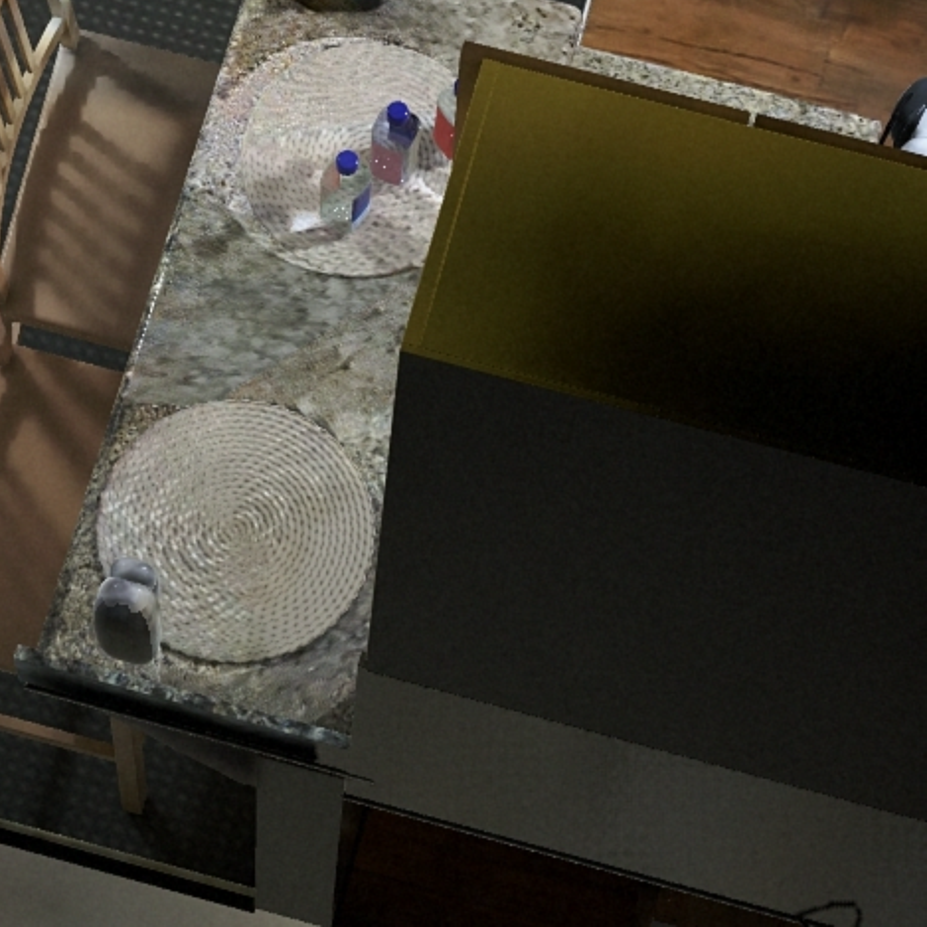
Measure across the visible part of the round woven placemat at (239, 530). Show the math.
True size ~ 37.9 cm
Edges: (147, 428), (327, 628)
Size in pixels = sqrt((327 - 147)**2 + (628 - 428)**2) = 269 px
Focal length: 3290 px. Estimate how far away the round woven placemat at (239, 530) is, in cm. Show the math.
Distance = focal length * true size / size in pixels = 3290 * 37.9 / 269 = 463.5 cm
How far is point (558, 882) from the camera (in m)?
5.326
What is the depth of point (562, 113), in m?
3.083
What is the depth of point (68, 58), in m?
5.079
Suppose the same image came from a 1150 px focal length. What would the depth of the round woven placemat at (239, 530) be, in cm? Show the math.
Distance = focal length * true size / size in pixels = 1150 * 37.9 / 269 = 162.0 cm
